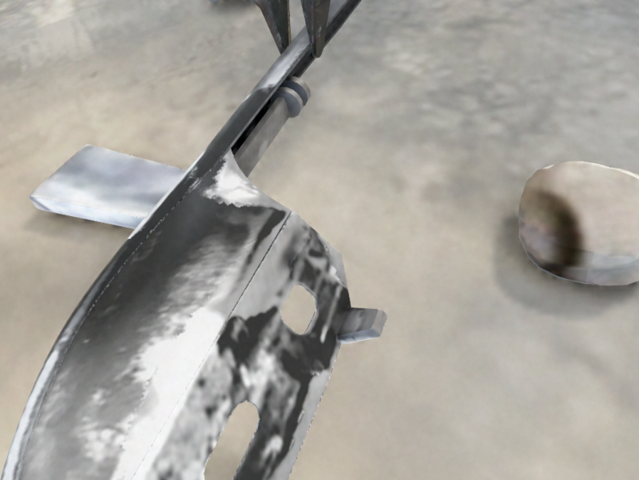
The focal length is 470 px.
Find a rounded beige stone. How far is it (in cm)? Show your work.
Pixel: (578, 199)
Endpoints: (588, 162), (588, 283)
Apparent size = 283 - 162 = 121 px
Actual size: about 6.8 cm
Depth = focal length * actual size / apparent size = 470 * 6.8 / 121 = 26.4 cm
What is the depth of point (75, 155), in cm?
35.6
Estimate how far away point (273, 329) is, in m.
0.16
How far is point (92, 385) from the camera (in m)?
0.14
